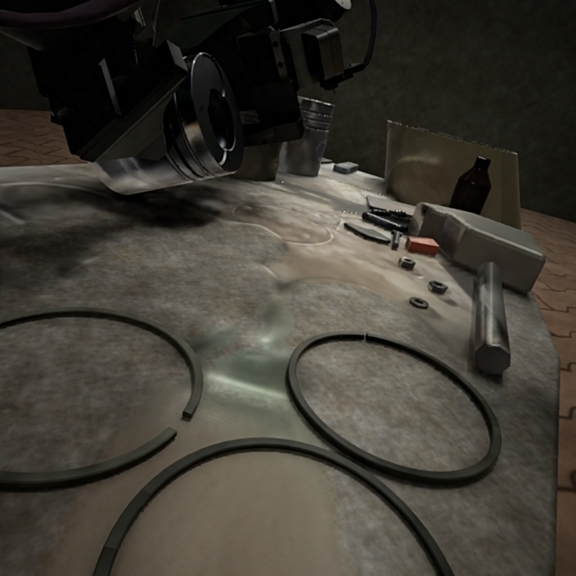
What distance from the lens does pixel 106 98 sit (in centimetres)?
27.7

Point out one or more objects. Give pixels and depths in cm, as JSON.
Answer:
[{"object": "dark grey split ring", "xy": [118, 464], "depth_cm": 14.9}, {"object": "dark grey piston ring", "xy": [140, 501], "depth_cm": 13.9}, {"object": "long steel bar", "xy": [487, 349], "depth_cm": 26.2}, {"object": "grey casting", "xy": [487, 238], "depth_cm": 44.2}, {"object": "brown bottle", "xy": [466, 190], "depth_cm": 61.0}]

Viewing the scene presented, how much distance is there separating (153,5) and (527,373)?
0.74 meters

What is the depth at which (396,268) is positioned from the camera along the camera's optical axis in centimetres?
41.8

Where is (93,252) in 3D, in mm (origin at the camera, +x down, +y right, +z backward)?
(-25, -138, -301)

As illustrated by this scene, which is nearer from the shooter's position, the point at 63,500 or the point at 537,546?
the point at 63,500

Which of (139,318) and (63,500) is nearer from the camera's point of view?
(63,500)

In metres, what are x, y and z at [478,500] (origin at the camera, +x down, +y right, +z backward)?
(0.088, 0.078, -0.175)

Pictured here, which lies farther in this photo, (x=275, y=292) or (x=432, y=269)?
(x=432, y=269)

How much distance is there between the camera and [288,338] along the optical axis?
10.04 inches

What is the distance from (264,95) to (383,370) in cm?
35.5

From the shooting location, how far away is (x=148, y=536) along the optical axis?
0.13 meters

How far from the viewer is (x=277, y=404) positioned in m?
0.20

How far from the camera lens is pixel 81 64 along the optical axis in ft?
0.87

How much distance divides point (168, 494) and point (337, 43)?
41.4cm

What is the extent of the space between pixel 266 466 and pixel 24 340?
13.0 centimetres

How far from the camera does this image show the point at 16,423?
0.521ft

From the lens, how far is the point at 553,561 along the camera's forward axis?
0.16 metres
